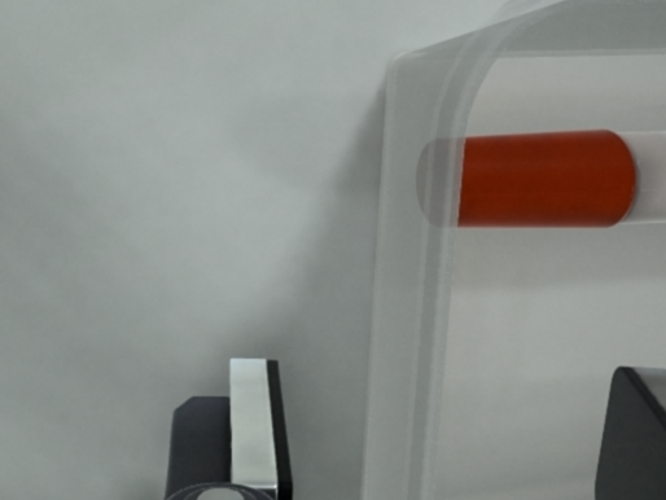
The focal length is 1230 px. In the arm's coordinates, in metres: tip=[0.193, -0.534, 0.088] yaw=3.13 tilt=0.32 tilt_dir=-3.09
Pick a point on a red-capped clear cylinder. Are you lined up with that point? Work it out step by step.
Red-capped clear cylinder: at (597, 188)
Where the gripper would land: (407, 393)
Gap right in the image ≈ 0.034 m
Gap up in the image ≈ 0.027 m
Image right, in the arm's axes = (cos(yaw), sin(yaw)) = (cos(3.13), sin(3.13)) = (-1.000, 0.012)
Image up, in the arm's axes = (-sin(yaw), cos(yaw)) = (-0.012, -1.000)
Move = gap right × image right + gap up × image up = 0.034 × (-1.000, 0.012) + 0.027 × (-0.012, -1.000) = (-0.034, -0.027) m
New position = tip + move = (0.193, -0.534) + (-0.034, -0.027) = (0.159, -0.561) m
Length of the move = √((-0.034)² + (-0.027)²) = 0.043 m
Lined up (within 0.02 m)? 0.043 ≥ 0.02, so no
